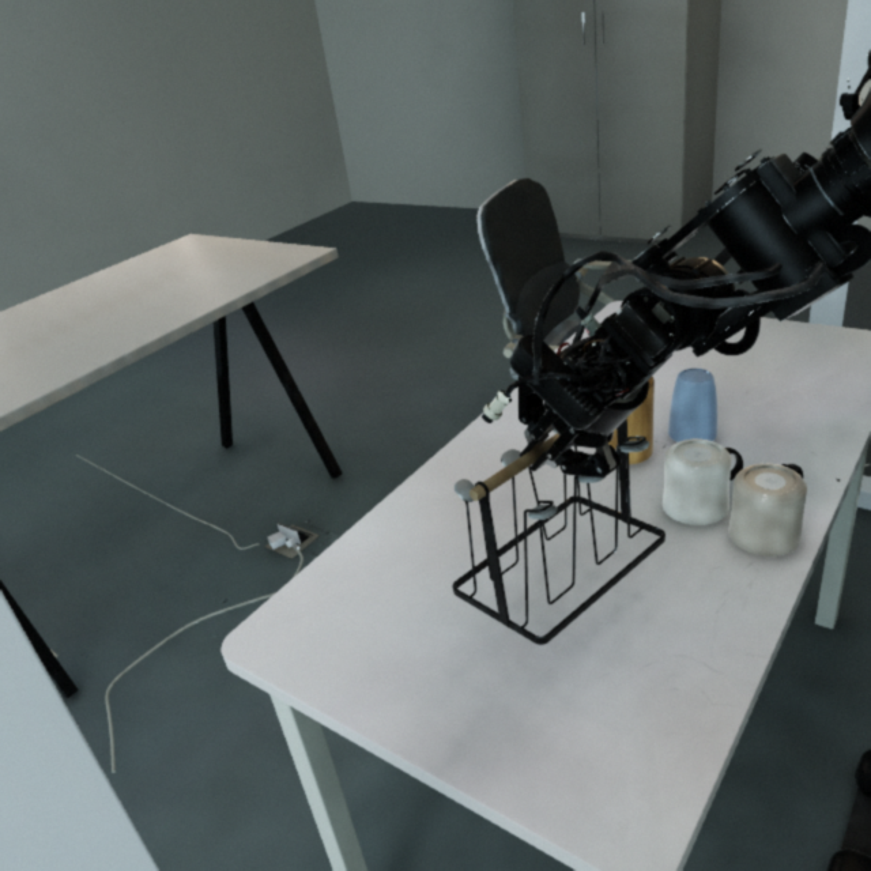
Who is nearer to the camera, the blue cup at [687, 389] or the black wire rack?
=> the black wire rack
The white mug at [768, 517] — real length? Don't use digits.
=> one hundred twenty millimetres
Can you tell me which is farther away, the white mug at [768, 517] or the desk at [203, 270]?
=> the desk
